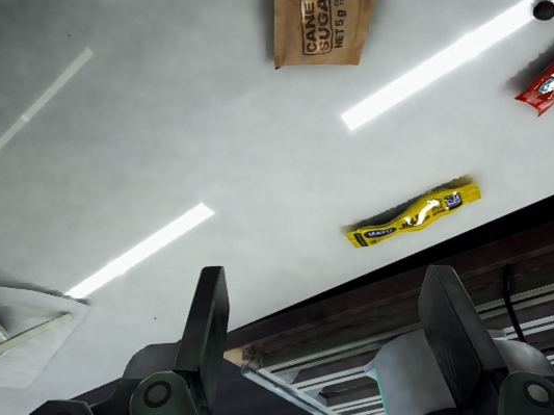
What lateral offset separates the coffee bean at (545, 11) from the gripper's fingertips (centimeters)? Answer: Seen from the wrist camera, the coffee bean at (545, 11) is offset from the fingertips by 11.8 centimeters right.
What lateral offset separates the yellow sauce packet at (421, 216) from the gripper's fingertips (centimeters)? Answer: Seen from the wrist camera, the yellow sauce packet at (421, 216) is offset from the fingertips by 9.1 centimeters right.
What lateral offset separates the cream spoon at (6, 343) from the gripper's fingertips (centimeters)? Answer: Seen from the wrist camera, the cream spoon at (6, 343) is offset from the fingertips by 28.7 centimeters left.
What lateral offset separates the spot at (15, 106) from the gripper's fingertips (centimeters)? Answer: Seen from the wrist camera, the spot at (15, 106) is offset from the fingertips by 17.8 centimeters left.
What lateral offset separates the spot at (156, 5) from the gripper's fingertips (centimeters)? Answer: Seen from the wrist camera, the spot at (156, 5) is offset from the fingertips by 8.0 centimeters left.
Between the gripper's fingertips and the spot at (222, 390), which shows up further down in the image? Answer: The spot at (222, 390) is further down in the image.
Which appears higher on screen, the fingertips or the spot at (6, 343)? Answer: The fingertips are higher in the frame.
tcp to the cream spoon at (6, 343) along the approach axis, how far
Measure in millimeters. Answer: Projected onto the approach axis, the distance from the fingertips to the cream spoon at (6, 343) comes to 127 millimeters.
